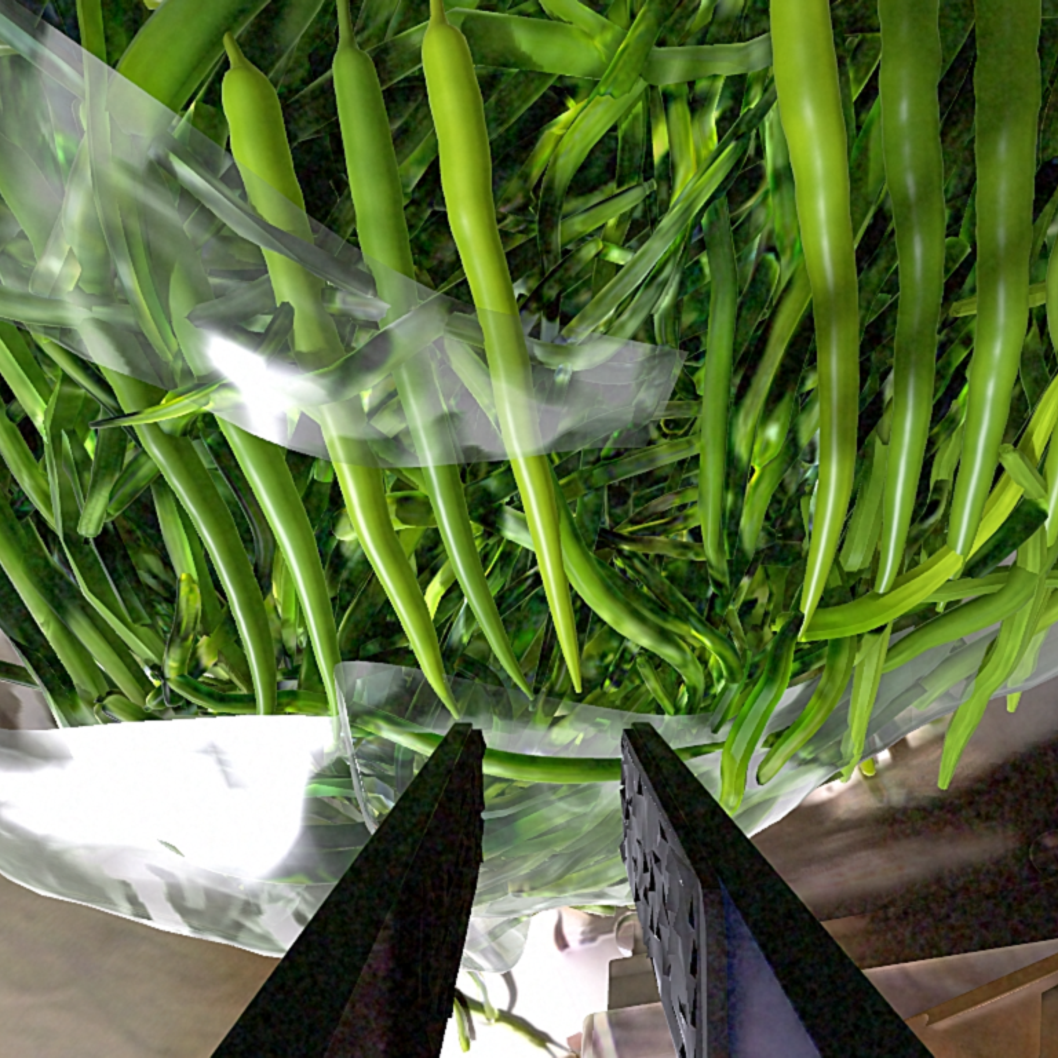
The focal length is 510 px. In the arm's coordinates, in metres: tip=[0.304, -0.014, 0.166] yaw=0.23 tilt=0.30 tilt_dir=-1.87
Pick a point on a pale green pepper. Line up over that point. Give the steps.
Pale green pepper: pixel (467, 124)
Spot straight below the gripper: (587, 615)
Gap right in the image ≈ -0.030 m
Gap up in the image ≈ 0.148 m
Image right, in the arm's axes = (cos(yaw), sin(yaw)) = (cos(0.23), sin(0.23)) = (0.974, 0.228)
Image up, in the arm's axes = (-sin(yaw), cos(yaw)) = (-0.228, 0.974)
Move = gap right · image right + gap up · image up = -0.030 · (0.974, 0.228) + 0.148 · (-0.228, 0.974) = (-0.063, 0.137) m
Target = tip + move = (0.304, -0.014) + (-0.063, 0.137) = (0.241, 0.123) m
Length of the move = √((-0.063)² + 0.137²) = 0.151 m
Lined up before the move (within 0.02 m)? 0.151 ≥ 0.02, so no
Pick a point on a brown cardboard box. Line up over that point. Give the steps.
Brown cardboard box: pixel (1009, 1032)
Spot straight below the gripper: (587, 615)
Gap right in the image ≈ 0.210 m
Gap up in the image ≈ -0.223 m
Image right, in the arm's axes = (cos(yaw), sin(yaw)) = (cos(0.23), sin(0.23)) = (0.974, 0.228)
Image up, in the arm's axes = (-sin(yaw), cos(yaw)) = (-0.228, 0.974)
Move = gap right · image right + gap up · image up = 0.210 · (0.974, 0.228) + (-0.223) · (-0.228, 0.974) = (0.255, -0.169) m
Target = tip + move = (0.304, -0.014) + (0.255, -0.169) = (0.559, -0.183) m
Length of the move = √(0.255² + (-0.169)²) = 0.306 m
Lined up before the move (within 0.02 m)? 0.306 ≥ 0.02, so no
